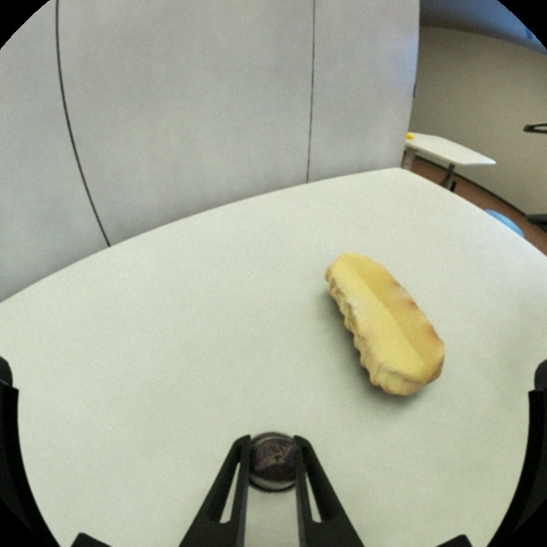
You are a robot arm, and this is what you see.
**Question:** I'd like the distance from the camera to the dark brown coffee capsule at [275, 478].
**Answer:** 3.0 inches

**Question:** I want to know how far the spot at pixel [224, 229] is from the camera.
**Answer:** 13.9 inches

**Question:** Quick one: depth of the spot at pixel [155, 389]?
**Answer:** 6.9 inches

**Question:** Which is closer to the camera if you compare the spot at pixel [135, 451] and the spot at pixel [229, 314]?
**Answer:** the spot at pixel [135, 451]

